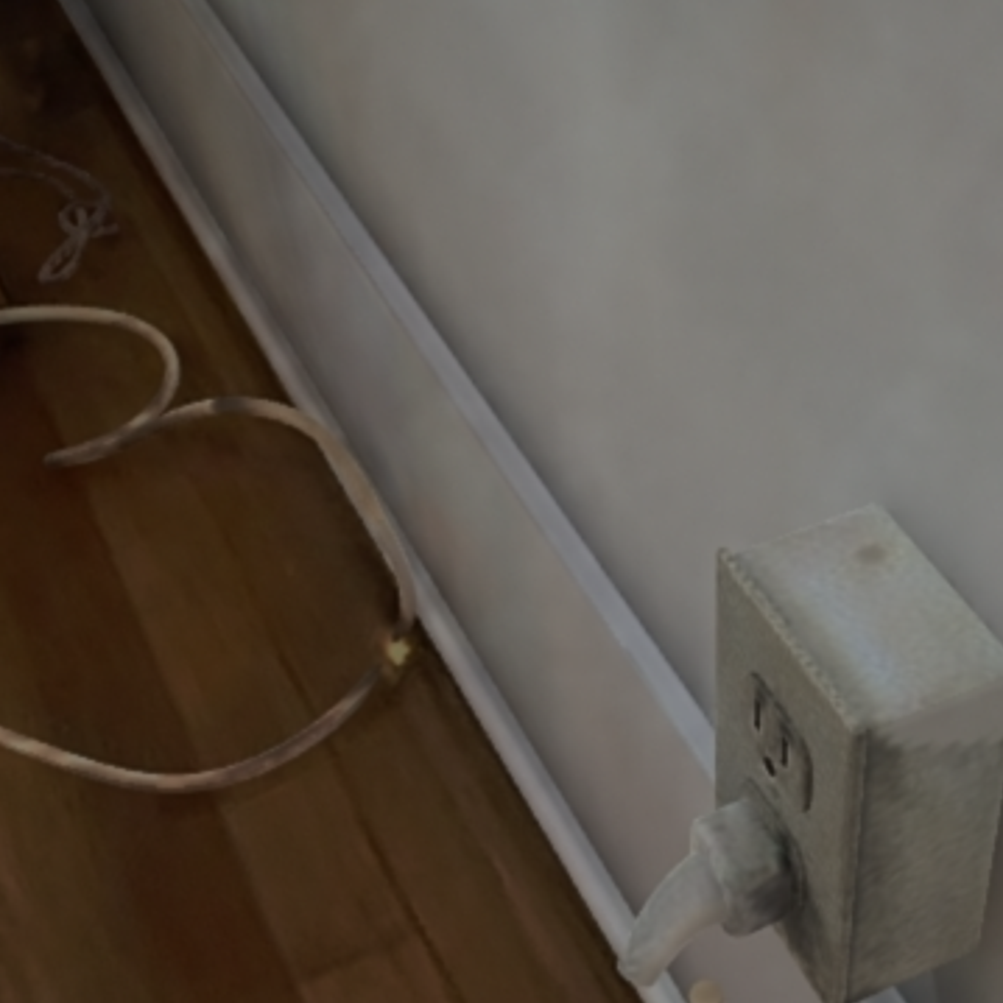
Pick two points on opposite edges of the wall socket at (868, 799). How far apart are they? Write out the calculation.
Actual size ≈ 12.1 cm
Edges: (868, 505), (868, 996)
Size in pixels = 996 - 505 = 491 px
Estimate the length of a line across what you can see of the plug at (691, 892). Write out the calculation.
Actual size ≈ 4.0 cm
Edges: (634, 922), (782, 846)
Size in pixels = sqrt((782 - 634)^2 + (922 - 846)^2) = 166 px
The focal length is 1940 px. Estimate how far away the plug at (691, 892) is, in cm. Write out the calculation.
Depth = focal length * actual size / size in pixels = 1940 * 4.0 / 166 = 46.7 cm
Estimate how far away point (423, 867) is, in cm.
80.0
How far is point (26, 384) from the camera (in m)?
1.037
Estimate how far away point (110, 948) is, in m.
0.771
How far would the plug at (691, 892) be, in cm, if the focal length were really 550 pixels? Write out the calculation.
Depth = focal length * actual size / size in pixels = 550 * 4.0 / 166 = 13.3 cm
